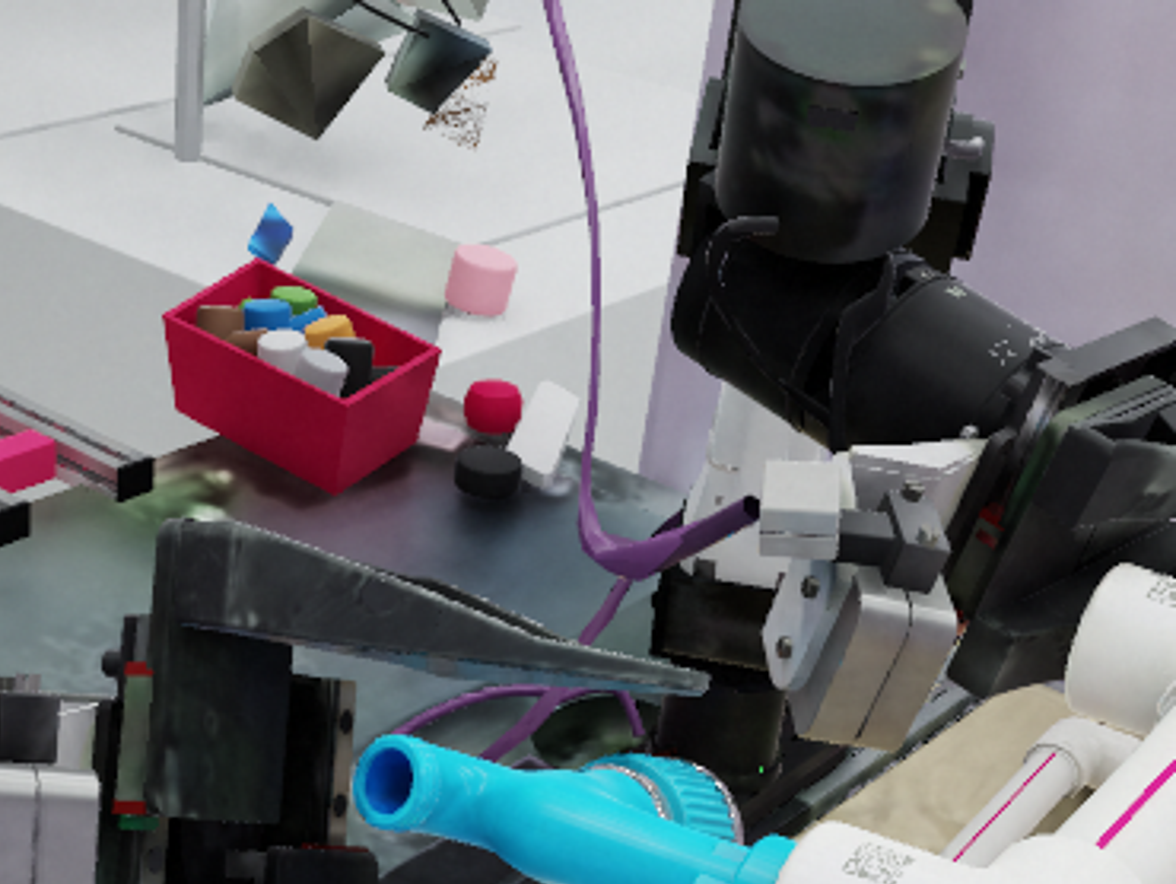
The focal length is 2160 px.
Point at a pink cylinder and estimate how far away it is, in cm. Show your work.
Location: (487, 278)
Endpoints: (471, 314), (489, 248)
Apparent size = sqrt((489 - 471)^2 + (314 - 248)^2) = 68 px
Real size: about 5.7 cm
Distance = focal length * real size / apparent size = 2160 * 5.7 / 68 = 181.1 cm
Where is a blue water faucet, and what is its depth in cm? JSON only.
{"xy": [653, 844], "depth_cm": 43.1}
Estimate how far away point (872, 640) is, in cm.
48.7
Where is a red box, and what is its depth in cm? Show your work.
Location: (386, 414)
Endpoints: (165, 312), (419, 437)
Apparent size = sqrt((419 - 165)^2 + (437 - 312)^2) = 283 px
Real size: about 19.6 cm
Distance = focal length * real size / apparent size = 2160 * 19.6 / 283 = 149.6 cm
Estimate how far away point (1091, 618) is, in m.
0.50
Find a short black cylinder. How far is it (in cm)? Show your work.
Location: (484, 472)
Endpoints: (455, 472), (520, 472)
Apparent size = 520 - 455 = 65 px
Real size: about 4.3 cm
Distance = focal length * real size / apparent size = 2160 * 4.3 / 65 = 142.9 cm
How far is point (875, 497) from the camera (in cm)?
51.5
